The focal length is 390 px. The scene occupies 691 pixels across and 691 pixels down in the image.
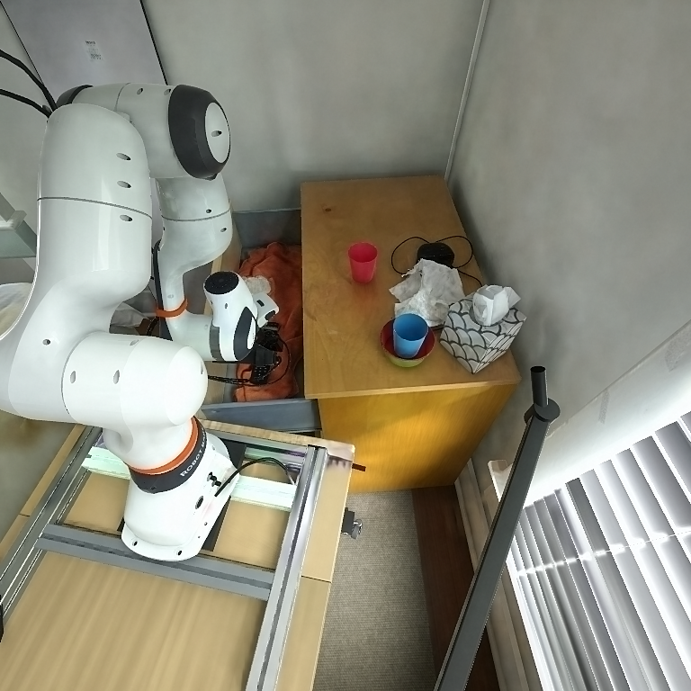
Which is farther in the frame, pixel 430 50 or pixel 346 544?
pixel 346 544

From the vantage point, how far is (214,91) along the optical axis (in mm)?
1142

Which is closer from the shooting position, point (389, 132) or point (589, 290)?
point (589, 290)

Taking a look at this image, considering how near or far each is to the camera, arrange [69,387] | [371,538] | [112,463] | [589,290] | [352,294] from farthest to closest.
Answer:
[371,538] > [352,294] > [112,463] > [589,290] > [69,387]

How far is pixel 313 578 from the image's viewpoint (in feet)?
2.209

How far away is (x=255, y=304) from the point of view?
91.2 centimetres

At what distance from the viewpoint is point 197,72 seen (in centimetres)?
110.1

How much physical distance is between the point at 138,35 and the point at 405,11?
70.0 centimetres

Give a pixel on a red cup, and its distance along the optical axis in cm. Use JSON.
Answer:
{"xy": [360, 253], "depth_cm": 102.6}

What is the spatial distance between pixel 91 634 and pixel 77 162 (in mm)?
712

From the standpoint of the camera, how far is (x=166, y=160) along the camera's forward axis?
0.485 metres

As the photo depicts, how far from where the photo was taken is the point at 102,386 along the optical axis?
405 millimetres

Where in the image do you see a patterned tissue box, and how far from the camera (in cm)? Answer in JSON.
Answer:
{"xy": [489, 311], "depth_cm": 75.3}

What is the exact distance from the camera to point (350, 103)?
1.186 meters

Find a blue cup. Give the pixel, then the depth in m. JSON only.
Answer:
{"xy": [414, 327], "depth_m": 0.884}

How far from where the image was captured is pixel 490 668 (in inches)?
45.38

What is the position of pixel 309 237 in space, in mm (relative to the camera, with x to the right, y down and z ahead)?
(-105, -320, 1143)

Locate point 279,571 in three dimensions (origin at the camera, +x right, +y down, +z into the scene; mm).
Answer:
(-110, 376, 643)

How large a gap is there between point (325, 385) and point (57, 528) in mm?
549

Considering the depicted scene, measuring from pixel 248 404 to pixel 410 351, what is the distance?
15.75 inches
